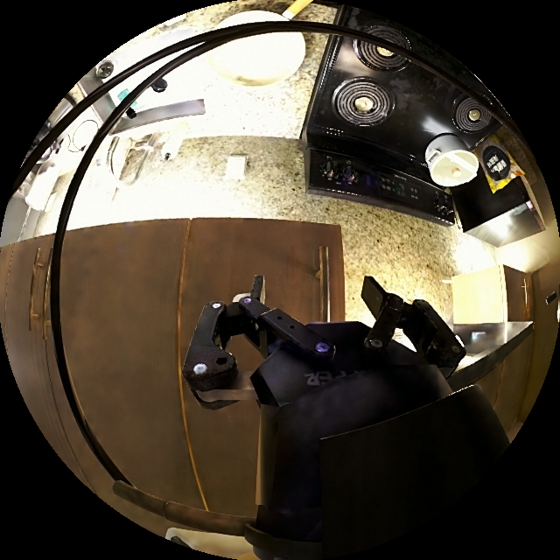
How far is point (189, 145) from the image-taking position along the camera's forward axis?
25.35 inches

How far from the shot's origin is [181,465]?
0.207 metres

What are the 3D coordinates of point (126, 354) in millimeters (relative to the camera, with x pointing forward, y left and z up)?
(235, 253, -123)

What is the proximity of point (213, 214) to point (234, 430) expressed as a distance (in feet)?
1.978

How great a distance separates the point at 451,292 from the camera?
2.227 ft

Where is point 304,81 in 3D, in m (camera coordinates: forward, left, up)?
(0.412, -0.085, 0.672)

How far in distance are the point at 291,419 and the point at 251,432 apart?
0.289m

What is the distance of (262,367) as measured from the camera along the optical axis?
0.244 ft

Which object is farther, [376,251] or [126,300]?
[376,251]

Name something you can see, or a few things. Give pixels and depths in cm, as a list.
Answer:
- white pot (439, 148): 44.8 cm

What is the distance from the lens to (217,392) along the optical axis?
0.069m

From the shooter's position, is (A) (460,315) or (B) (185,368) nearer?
(B) (185,368)

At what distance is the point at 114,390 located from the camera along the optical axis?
0.712ft

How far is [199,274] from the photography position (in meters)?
0.274

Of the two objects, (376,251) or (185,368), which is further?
(376,251)

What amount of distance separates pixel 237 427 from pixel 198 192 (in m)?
0.699

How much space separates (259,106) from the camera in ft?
1.730

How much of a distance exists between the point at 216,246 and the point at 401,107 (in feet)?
2.527
